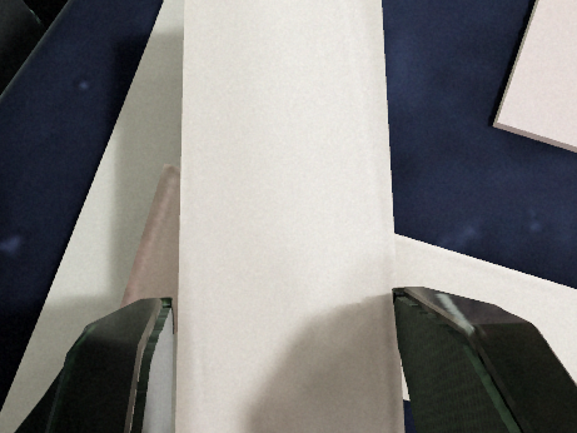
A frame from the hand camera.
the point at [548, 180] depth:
0.144 m
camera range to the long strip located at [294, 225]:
0.105 m
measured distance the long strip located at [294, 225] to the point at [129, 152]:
0.045 m
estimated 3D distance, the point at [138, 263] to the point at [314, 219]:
0.038 m
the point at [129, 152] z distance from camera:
0.135 m
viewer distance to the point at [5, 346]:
0.130 m
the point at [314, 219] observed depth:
0.106 m
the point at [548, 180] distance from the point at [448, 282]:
0.032 m
